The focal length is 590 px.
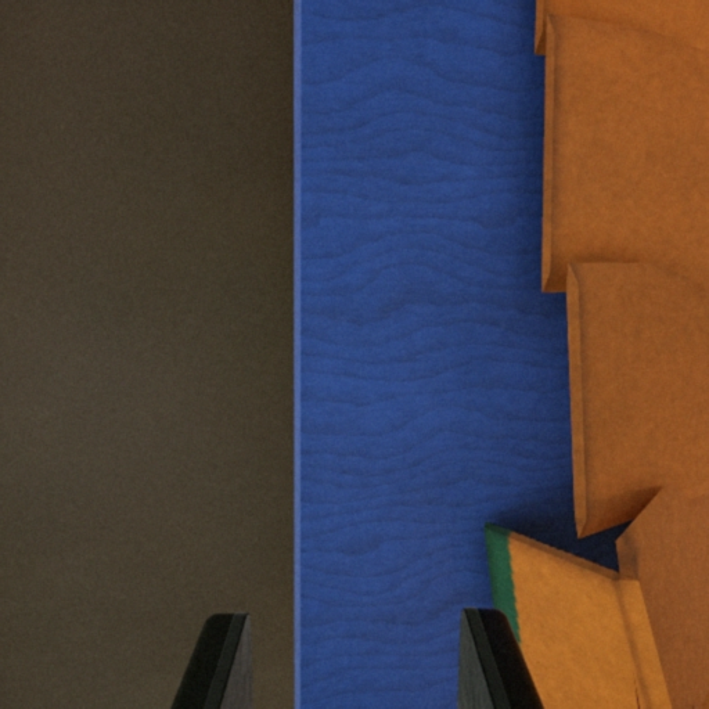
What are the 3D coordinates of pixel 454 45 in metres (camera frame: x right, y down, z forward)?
(0.030, -0.092, 0.176)

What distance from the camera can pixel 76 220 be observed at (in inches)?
9.55

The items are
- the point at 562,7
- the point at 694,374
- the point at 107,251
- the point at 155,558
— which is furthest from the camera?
the point at 155,558

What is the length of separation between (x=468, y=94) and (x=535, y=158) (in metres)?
0.029

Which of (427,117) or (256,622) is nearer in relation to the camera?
(427,117)

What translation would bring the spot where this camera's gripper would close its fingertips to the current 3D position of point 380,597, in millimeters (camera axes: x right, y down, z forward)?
(9, 36, 111)

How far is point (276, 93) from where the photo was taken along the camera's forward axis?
9.82 inches

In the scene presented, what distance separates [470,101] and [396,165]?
0.030 meters

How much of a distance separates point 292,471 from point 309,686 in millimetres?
97

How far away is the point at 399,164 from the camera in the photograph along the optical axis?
17.8 cm

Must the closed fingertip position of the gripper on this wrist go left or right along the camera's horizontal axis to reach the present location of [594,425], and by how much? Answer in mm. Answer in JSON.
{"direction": "right", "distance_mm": 69}

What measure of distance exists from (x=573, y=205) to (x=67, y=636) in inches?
11.00

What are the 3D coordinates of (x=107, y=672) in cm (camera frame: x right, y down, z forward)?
(-11.6, 14.9, 27.8)

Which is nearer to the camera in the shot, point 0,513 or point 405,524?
point 405,524

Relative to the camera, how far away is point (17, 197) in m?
0.237

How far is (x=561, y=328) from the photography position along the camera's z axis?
19.8 centimetres

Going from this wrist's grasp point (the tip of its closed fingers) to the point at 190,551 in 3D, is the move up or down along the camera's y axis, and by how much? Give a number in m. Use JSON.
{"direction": "down", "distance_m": 0.045}

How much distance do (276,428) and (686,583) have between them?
0.170 metres

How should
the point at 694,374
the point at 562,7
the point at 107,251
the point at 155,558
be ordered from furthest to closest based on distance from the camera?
1. the point at 155,558
2. the point at 107,251
3. the point at 694,374
4. the point at 562,7

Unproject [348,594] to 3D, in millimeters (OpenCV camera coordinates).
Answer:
(-2, 81, 199)

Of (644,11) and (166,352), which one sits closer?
(644,11)

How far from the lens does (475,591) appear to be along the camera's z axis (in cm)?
20.9

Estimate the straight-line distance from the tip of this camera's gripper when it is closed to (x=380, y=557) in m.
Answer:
0.110

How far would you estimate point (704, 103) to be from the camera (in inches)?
7.33

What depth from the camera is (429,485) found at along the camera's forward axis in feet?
0.651

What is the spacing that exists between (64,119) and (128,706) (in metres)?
0.267

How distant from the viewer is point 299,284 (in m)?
0.181
